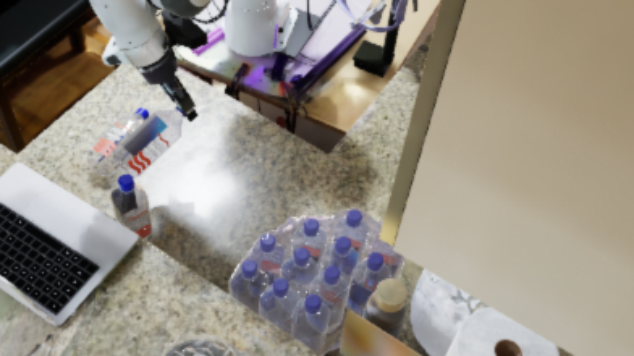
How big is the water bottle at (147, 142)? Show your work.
Actual span ≈ 16.1 cm
Edges: (121, 169), (179, 111)
Apparent span = √((179 − 121)² + (169 − 111)²) = 82 px
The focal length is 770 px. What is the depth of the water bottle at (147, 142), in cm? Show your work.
Depth = focal length × actual span ÷ apparent span = 770 × 16.1 ÷ 82 = 151.2 cm
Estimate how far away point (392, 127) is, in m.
1.765
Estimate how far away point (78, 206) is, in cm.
146.6
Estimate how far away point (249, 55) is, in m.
1.972
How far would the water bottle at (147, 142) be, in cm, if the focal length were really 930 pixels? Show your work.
Depth = focal length × actual span ÷ apparent span = 930 × 16.1 ÷ 82 = 182.6 cm
